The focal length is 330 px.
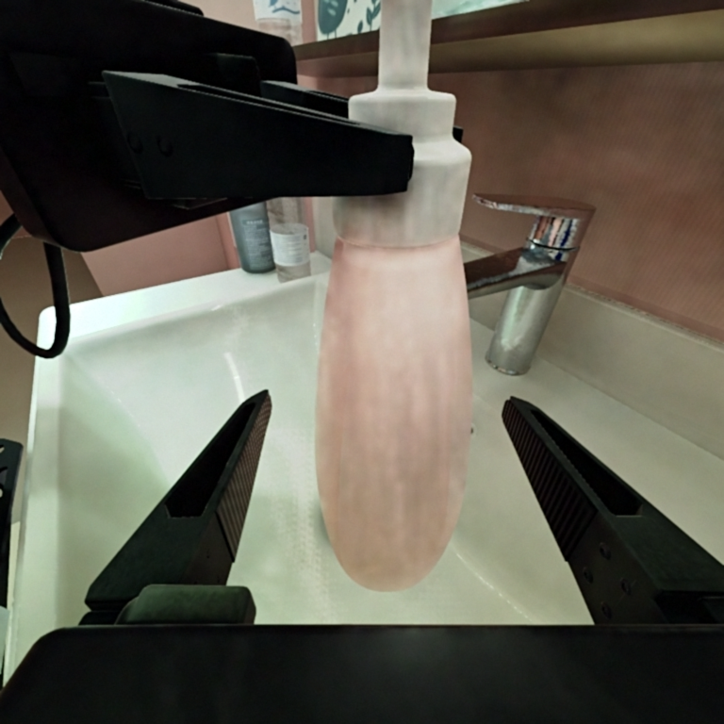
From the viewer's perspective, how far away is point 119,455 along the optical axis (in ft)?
1.004

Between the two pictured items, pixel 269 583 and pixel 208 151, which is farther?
pixel 269 583

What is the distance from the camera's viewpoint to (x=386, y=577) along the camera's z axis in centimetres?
10.8

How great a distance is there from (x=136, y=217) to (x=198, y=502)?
0.084 m

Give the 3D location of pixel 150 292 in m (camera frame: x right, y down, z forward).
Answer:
(-0.366, -0.120, 0.570)

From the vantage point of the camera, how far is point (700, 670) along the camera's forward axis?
0.037 meters

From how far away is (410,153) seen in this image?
6.5 centimetres

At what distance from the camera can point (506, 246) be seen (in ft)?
1.213

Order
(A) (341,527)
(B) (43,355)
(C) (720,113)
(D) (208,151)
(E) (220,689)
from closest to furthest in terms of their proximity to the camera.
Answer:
(E) (220,689)
(D) (208,151)
(A) (341,527)
(B) (43,355)
(C) (720,113)

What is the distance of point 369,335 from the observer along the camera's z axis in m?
0.079

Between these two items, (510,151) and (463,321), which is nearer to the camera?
(463,321)

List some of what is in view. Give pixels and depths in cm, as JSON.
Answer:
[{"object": "chrome faucet", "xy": [525, 270], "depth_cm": 23.5}, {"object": "pink soap pump bottle", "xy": [413, 486], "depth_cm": 8.5}]

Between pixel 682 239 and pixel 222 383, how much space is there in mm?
462

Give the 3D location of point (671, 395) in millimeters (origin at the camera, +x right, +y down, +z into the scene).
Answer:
(263, 28, 279)

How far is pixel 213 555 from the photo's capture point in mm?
72

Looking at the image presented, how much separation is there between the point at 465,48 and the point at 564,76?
9.2cm

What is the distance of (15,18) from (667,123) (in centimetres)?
35.0

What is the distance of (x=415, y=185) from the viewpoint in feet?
0.238
